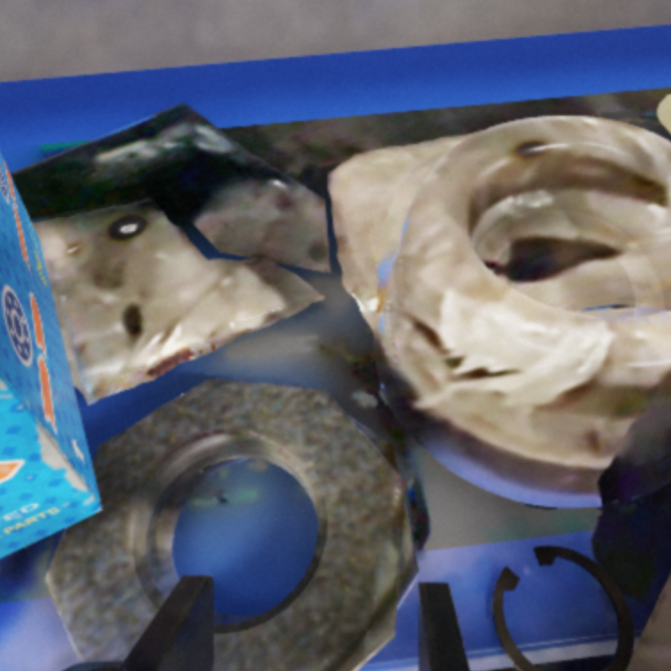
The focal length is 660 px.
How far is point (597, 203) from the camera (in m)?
0.269
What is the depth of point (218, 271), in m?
0.307
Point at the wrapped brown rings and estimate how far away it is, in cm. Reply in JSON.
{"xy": [611, 308], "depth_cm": 27.1}
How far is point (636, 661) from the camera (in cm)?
22.4
